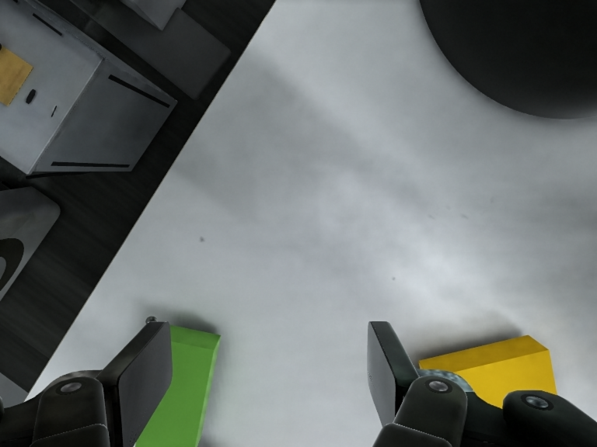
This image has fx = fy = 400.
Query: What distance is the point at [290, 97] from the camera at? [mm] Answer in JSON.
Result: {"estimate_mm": 215}
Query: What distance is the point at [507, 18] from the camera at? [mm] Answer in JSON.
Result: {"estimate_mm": 169}
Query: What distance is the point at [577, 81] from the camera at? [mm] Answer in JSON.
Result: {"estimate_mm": 178}
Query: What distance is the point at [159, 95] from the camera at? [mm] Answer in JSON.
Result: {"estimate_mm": 891}
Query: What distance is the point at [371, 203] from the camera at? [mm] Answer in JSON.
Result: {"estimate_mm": 223}
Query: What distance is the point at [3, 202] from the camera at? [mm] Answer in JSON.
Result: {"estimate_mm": 875}
